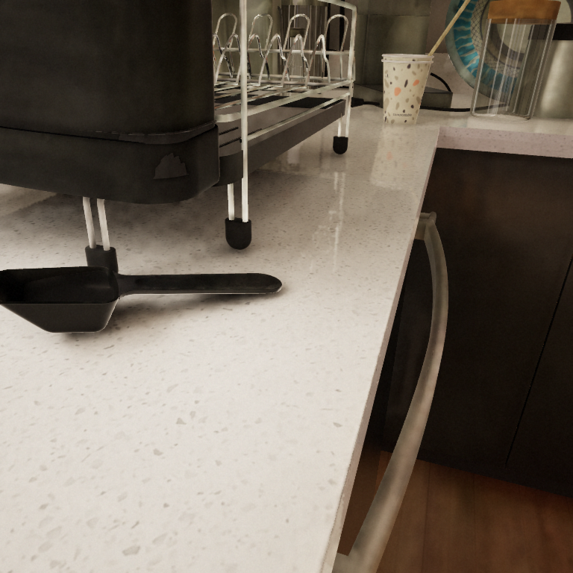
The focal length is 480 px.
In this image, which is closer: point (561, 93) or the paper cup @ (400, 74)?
the paper cup @ (400, 74)
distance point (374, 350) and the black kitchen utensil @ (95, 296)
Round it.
14 centimeters
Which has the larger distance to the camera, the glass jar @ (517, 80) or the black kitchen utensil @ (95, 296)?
the glass jar
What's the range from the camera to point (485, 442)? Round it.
118 centimeters
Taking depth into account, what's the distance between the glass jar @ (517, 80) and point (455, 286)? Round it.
41 centimeters
